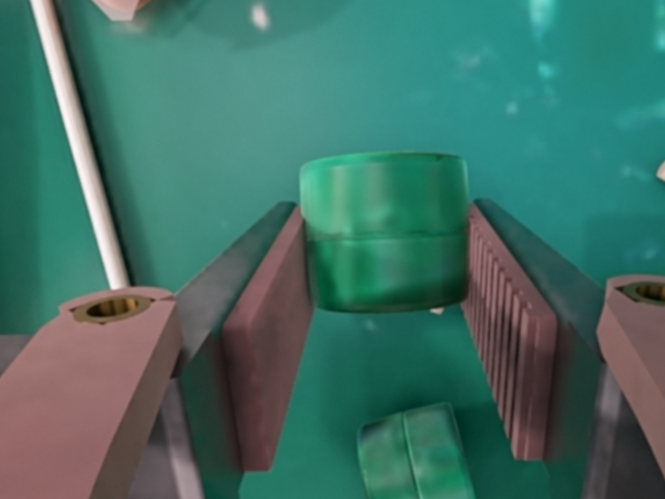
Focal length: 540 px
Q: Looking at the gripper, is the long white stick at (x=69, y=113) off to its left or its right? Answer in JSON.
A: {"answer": "left"}
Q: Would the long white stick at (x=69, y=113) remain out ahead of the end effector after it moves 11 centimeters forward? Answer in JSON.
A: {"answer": false}
